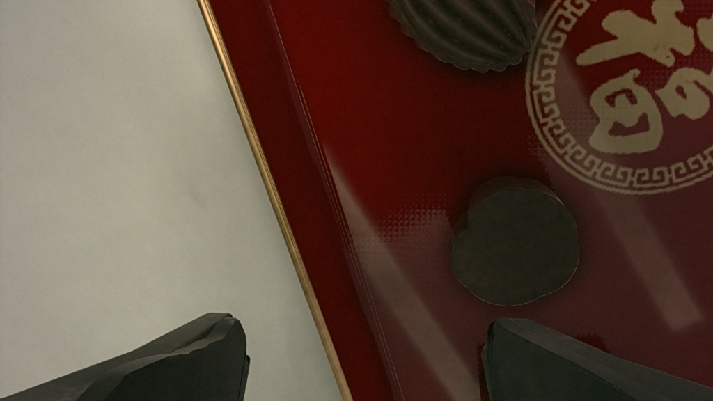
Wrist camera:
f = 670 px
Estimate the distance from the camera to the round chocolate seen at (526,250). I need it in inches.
5.8
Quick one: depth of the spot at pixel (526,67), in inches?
5.8
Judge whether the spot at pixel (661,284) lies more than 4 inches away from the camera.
yep
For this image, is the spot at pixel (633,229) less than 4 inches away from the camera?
nope
